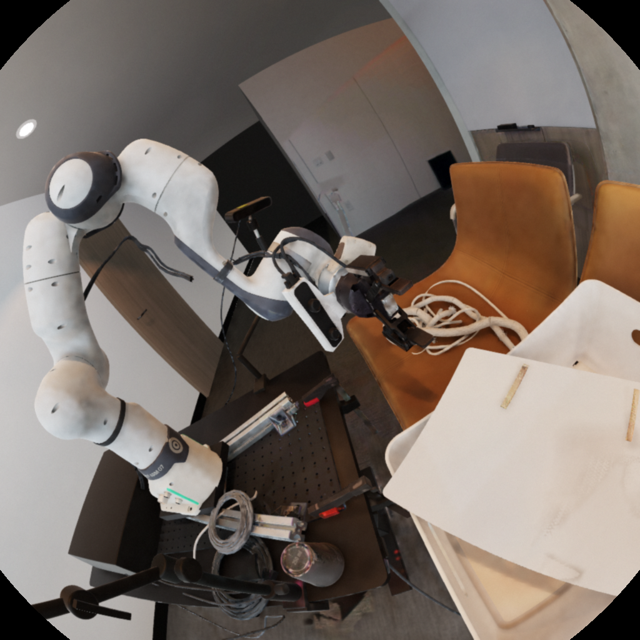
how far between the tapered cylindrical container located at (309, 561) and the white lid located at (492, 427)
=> Close to 0.288 m.
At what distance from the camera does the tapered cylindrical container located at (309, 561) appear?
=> Roughly 0.275 m.
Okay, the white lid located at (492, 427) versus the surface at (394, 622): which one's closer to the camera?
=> That's the white lid located at (492, 427).
